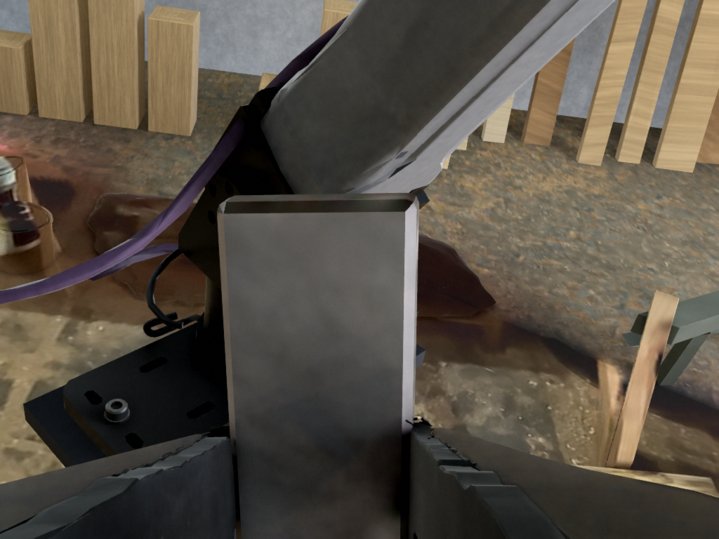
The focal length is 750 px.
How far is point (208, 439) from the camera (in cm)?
8.0
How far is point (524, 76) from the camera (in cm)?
24.3
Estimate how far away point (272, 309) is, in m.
0.078
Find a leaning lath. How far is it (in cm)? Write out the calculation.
Pixel: (658, 316)
Endpoints: (617, 468), (667, 294)
Size in pixels = √((667 - 617)² + (468 - 294)²) = 181 px
Actual size ≈ 38.9 cm
Depth = focal length × actual size / size in pixels = 750 × 38.9 / 181 = 161.2 cm
